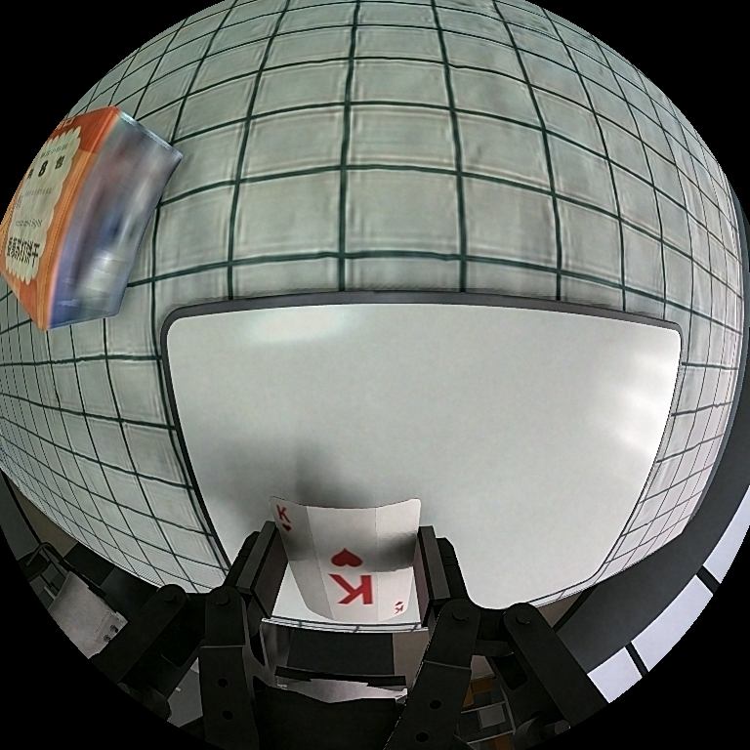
The left/right displacement of point [667, 402] relative to the tool tip is 8 in right.
I need to move sideways to line up with point [224, 522], and the move is 3 in left.
The forward offset of point [155, 392] from the gripper's fingertips along the approach axis is 1 in.
The left-right offset of point [155, 392] with respect to the end effector is 4 in left.
The approach-axis offset between the TCP and point [667, 402] is 1 in.
To line up on point [667, 402], the camera view shows the gripper should go up.
